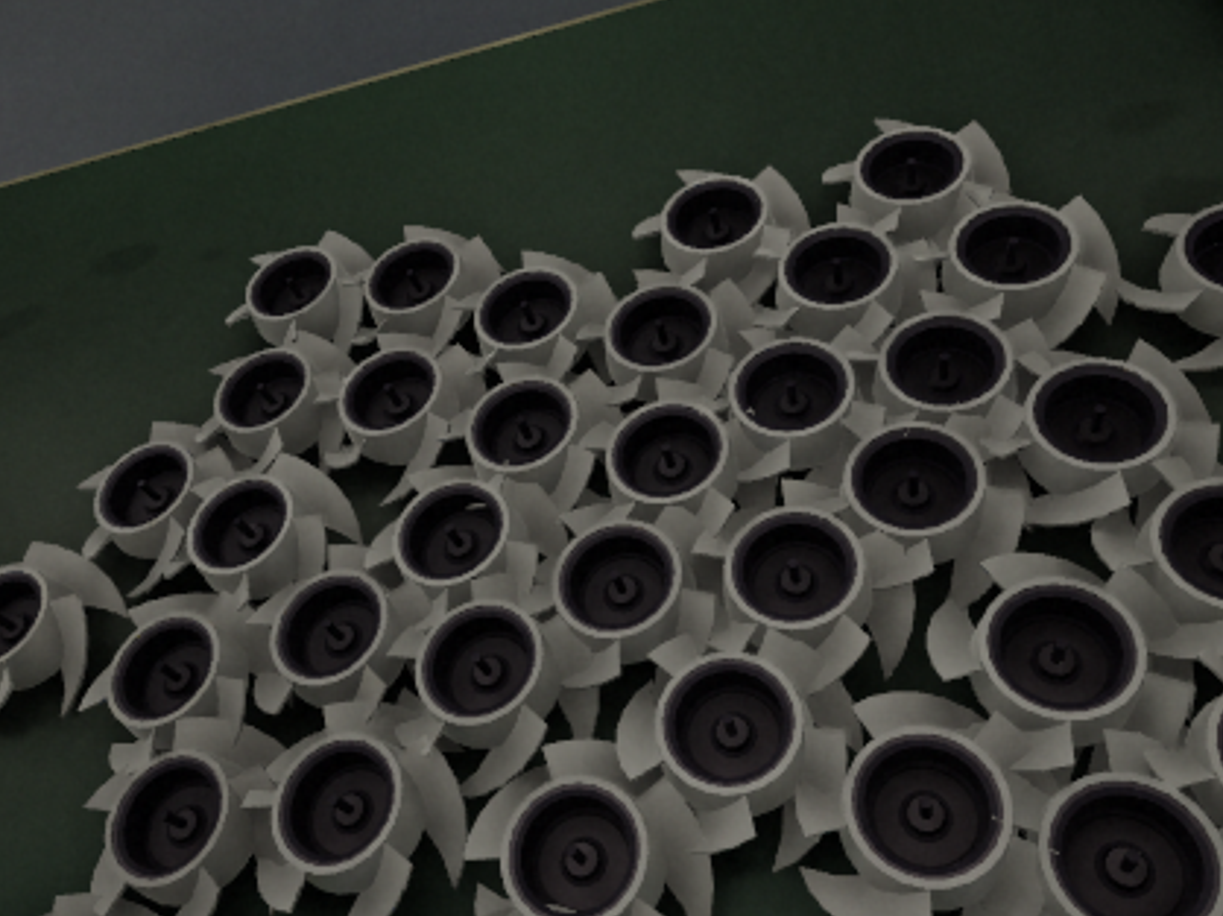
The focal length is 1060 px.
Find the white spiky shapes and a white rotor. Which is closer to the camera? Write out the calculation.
White spiky shapes: at (887, 820), depth ~ 17.1 cm
White rotor: at (256, 537), depth ~ 23.4 cm
Depths: 17.1 < 23.4
Answer: white spiky shapes
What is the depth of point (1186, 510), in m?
0.181
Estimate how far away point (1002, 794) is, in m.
0.162
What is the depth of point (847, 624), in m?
0.184
